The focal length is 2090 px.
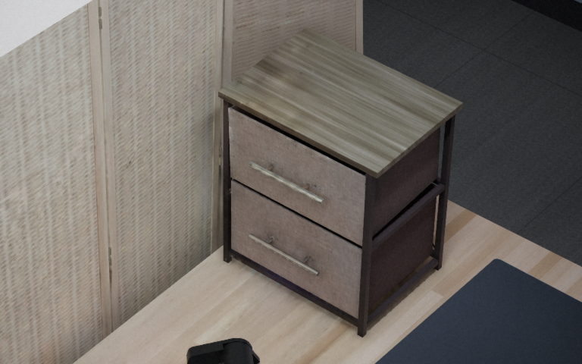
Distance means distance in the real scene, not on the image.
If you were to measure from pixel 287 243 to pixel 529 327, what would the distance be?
1.274 m

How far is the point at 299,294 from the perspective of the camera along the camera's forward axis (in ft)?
15.208

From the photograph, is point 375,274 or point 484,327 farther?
point 375,274

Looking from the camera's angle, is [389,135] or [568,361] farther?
[389,135]

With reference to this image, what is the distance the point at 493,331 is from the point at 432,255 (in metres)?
1.373

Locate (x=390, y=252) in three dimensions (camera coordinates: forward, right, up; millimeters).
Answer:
(4541, 216, -152)

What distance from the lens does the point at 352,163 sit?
14.075 feet

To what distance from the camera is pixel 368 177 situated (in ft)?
14.046

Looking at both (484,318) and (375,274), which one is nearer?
(484,318)

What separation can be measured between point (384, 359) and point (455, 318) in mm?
153

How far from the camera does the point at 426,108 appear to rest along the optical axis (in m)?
4.421

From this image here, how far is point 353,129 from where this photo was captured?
436.3cm

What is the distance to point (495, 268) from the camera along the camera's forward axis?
11.412 feet

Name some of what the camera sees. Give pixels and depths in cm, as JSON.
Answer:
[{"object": "brown drawer chest", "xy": [345, 120], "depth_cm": 438.4}]

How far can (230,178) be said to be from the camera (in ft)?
15.075

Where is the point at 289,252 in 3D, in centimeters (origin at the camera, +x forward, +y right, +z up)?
(459.0, -0.4, -15.6)

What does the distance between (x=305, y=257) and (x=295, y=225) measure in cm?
8.2

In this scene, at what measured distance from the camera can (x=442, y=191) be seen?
4.580 metres
